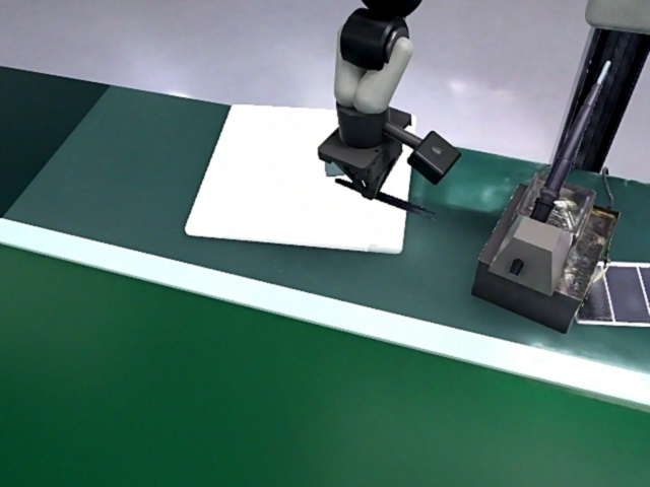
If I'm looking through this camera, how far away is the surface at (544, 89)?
Approx. 214.9 centimetres
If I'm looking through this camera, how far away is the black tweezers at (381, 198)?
Approx. 75.4 centimetres
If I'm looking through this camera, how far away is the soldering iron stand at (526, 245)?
Approx. 64.8 centimetres
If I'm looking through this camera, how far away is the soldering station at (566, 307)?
Approx. 69.1 centimetres
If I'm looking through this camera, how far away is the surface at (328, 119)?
Approx. 97.3 centimetres
